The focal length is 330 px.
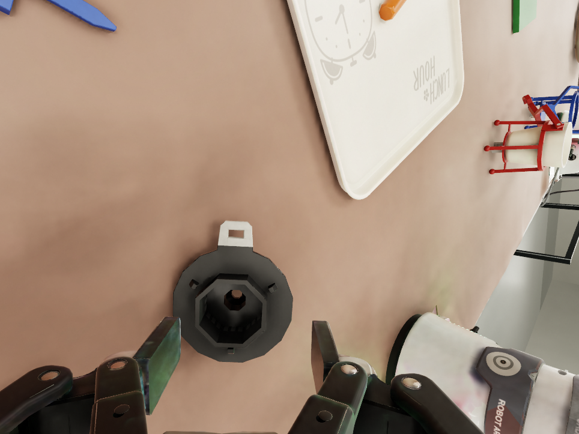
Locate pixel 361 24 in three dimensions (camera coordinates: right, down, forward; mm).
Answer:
(67, -179, 316)

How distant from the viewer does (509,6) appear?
630 millimetres

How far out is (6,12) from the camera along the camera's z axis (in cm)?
14.2

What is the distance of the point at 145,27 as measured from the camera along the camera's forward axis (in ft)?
0.608

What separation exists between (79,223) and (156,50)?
4.23 inches

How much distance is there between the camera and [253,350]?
22.0 centimetres

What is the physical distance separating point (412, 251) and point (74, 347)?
413 mm

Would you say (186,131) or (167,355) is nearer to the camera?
(167,355)

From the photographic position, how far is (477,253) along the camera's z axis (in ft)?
2.274

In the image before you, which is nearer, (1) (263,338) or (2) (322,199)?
(1) (263,338)

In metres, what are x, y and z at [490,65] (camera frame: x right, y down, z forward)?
(0.349, -0.263, 0.598)

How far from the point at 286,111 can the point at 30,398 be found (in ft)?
0.776

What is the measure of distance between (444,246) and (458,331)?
0.147 metres

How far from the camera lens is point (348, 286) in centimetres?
36.3

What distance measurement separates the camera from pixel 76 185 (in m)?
0.169

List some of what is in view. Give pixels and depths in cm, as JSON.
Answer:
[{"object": "blue hanger", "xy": [554, 103], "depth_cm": 74.7}, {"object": "dark grey disc", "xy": [207, 322], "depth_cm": 21.5}, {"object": "white cup", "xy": [561, 144], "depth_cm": 56.1}]

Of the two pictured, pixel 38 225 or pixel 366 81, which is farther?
pixel 366 81

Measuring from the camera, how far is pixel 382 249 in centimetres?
40.9
